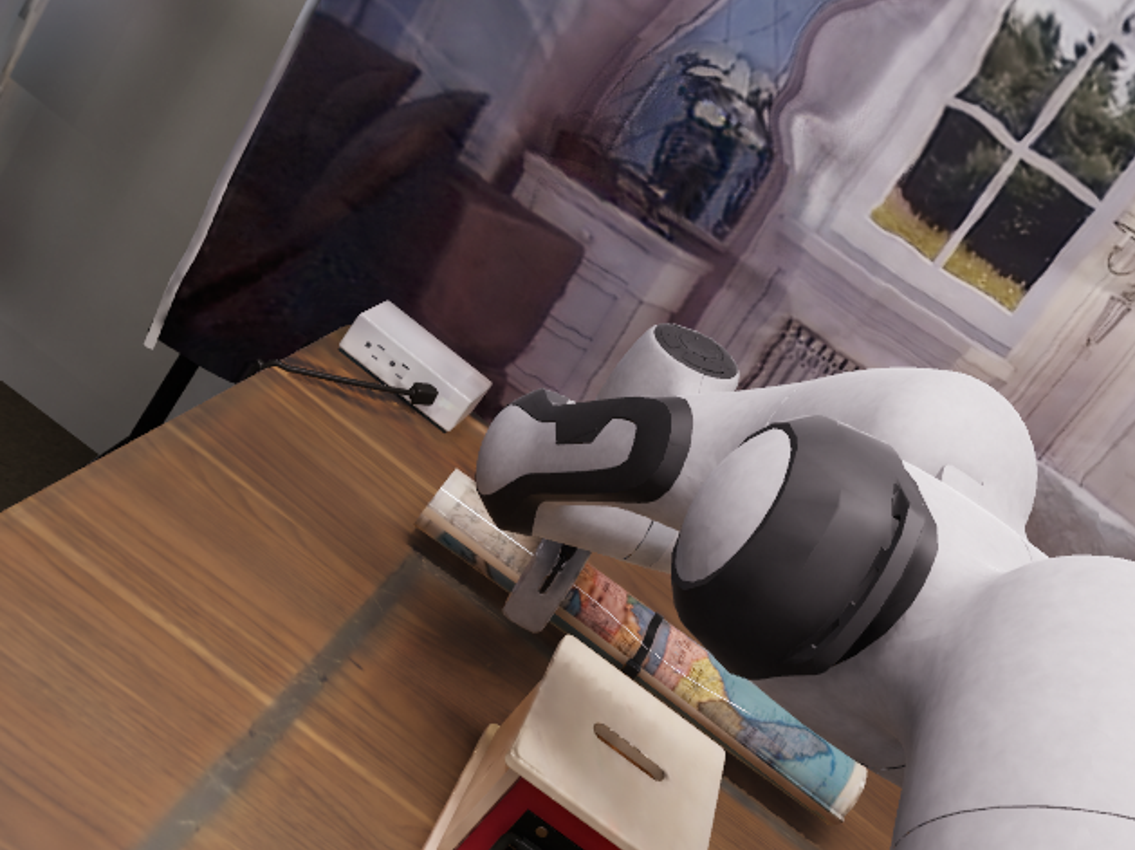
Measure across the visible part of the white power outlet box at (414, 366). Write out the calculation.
Real size ~ 14.7 cm
Opposite edges: (355, 319), (472, 411)
Size in pixels = sqrt((472 - 355)**2 + (411 - 319)**2) = 149 px
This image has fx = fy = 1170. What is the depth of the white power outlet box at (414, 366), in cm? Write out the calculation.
Distance = focal length * real size / size in pixels = 1170 * 14.7 / 149 = 115.4 cm
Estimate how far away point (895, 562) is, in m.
0.38
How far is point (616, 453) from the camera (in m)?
0.66
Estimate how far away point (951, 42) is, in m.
1.05
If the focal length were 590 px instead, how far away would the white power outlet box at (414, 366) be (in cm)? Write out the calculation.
Distance = focal length * real size / size in pixels = 590 * 14.7 / 149 = 58.2 cm
